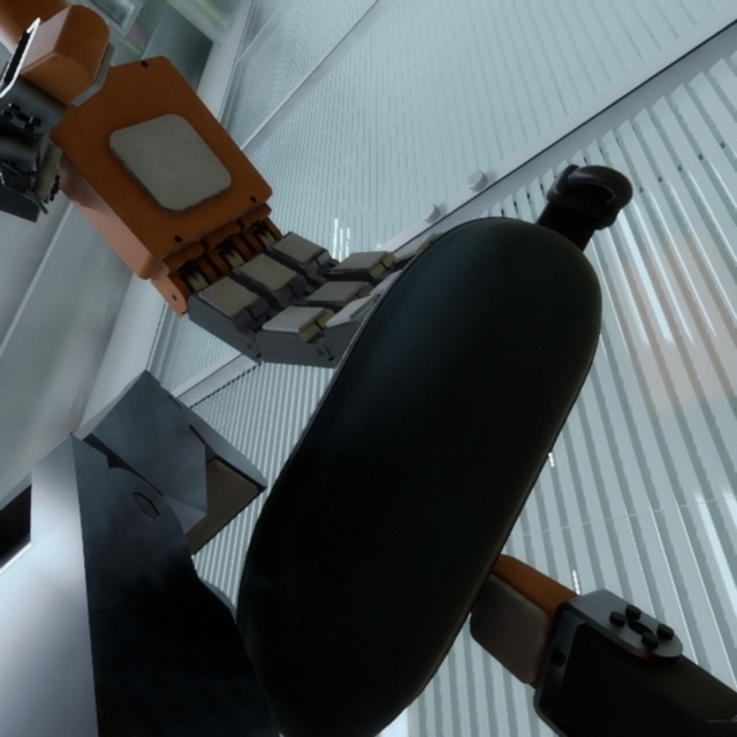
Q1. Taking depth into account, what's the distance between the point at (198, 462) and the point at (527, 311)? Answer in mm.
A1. 87

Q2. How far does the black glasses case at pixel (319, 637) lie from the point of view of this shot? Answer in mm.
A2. 122

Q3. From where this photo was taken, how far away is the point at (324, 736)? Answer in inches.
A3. 5

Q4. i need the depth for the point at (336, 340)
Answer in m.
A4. 0.27

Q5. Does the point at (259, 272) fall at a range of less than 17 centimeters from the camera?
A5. No

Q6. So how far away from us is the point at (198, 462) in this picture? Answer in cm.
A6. 11

